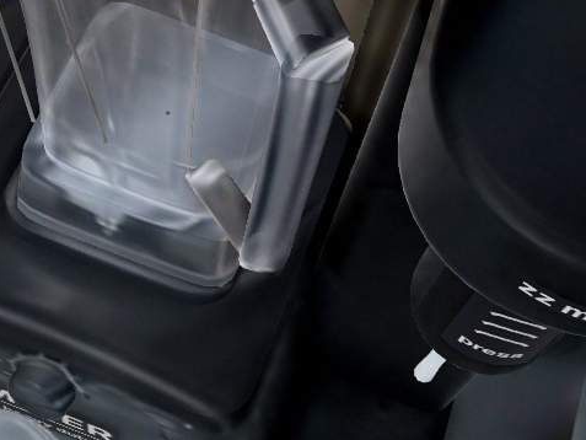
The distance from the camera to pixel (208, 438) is 0.445 m.
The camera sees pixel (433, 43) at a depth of 0.252 m.
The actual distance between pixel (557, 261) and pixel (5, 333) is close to 0.283 m.
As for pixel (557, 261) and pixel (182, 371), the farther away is pixel (182, 371).
